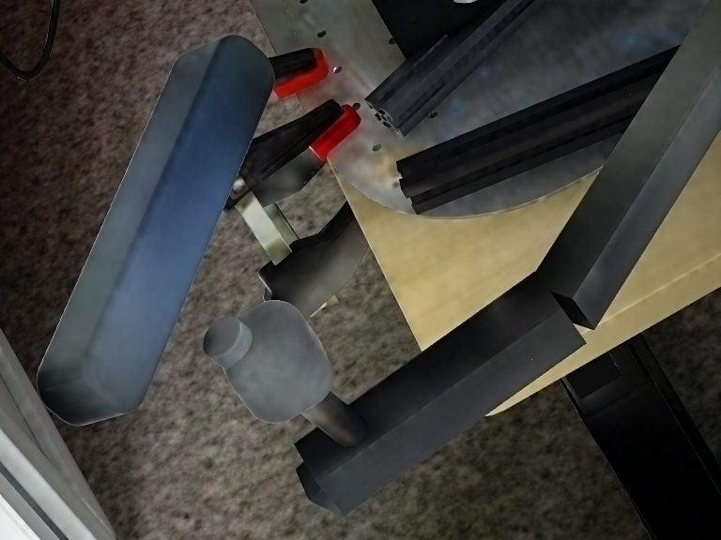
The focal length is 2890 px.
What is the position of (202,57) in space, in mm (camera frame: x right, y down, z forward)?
(-62, -83, 1133)

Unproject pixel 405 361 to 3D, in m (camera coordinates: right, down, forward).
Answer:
(0.041, 0.085, 2.682)

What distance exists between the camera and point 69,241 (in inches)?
117.18

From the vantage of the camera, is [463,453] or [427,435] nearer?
[427,435]

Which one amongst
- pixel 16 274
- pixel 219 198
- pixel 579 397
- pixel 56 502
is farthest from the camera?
pixel 16 274

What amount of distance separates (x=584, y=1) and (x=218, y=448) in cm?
98.6

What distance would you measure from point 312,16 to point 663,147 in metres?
0.801

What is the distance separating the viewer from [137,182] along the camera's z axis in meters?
1.106

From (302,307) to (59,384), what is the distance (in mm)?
846

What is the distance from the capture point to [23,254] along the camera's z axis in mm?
2994

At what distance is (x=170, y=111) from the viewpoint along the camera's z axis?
3.687ft

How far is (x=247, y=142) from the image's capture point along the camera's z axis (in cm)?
112.4

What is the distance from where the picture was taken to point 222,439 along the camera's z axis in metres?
2.717

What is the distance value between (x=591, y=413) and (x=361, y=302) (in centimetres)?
69.7

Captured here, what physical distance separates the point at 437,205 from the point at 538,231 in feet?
0.243

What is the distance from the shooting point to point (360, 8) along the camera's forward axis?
6.266ft

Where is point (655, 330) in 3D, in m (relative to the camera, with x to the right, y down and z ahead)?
(0.263, 0.054, 2.581)

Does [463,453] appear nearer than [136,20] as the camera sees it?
Yes

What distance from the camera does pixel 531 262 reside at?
1.713m

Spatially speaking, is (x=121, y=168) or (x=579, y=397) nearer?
(x=579, y=397)

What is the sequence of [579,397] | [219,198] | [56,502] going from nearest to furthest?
[219,198] < [579,397] < [56,502]

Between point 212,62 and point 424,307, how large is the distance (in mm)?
618

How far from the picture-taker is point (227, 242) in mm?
2879
